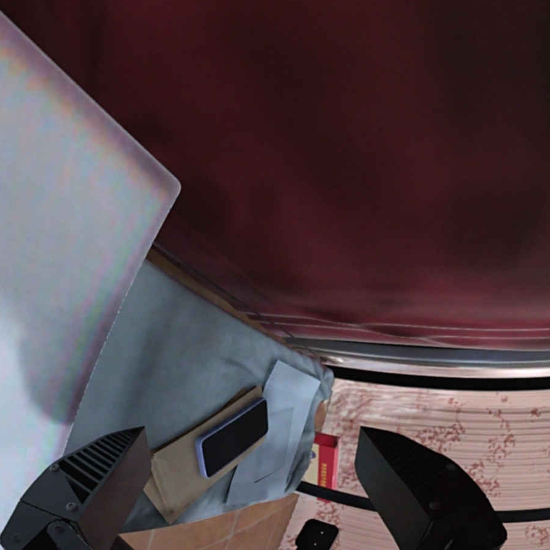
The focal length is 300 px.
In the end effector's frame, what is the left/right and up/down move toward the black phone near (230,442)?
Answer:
The sideways and vertical offset from the gripper's axis to the black phone near (230,442) is 1.2 inches to the left and 7.8 inches down.
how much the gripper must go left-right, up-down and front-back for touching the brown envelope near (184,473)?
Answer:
The move is 3.5 inches to the left, 8.4 inches down and 7.5 inches forward.
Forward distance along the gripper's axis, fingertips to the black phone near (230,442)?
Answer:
Estimated 9.9 inches.
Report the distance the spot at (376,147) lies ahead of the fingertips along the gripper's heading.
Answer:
Still 7.5 inches.
